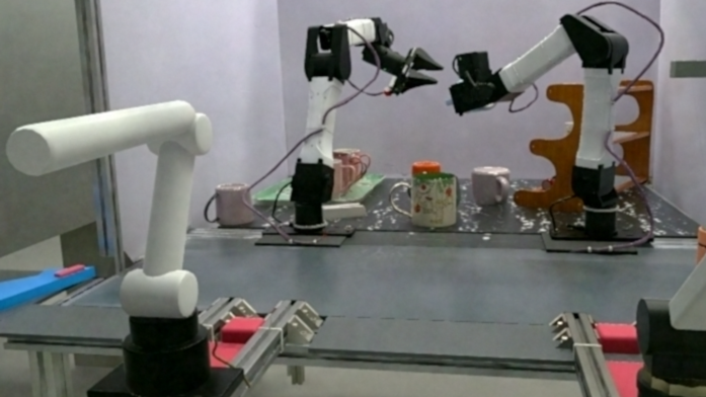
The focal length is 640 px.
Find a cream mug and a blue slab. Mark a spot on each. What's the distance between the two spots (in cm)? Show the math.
Cream mug: at (424, 200), depth ≈ 142.7 cm
Blue slab: at (20, 290), depth ≈ 100.8 cm
Difference across the image ≈ 67.9 cm
Depth difference = 142.7 − 100.8 = 41.9 cm
Distance = √(difference across the image² + depth difference²) = √(67.9² + 41.9²) = 79.8 cm
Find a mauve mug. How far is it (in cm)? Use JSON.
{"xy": [491, 190], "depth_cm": 165.2}
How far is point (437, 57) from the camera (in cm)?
204.9
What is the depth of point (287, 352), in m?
0.870
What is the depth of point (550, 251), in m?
1.229
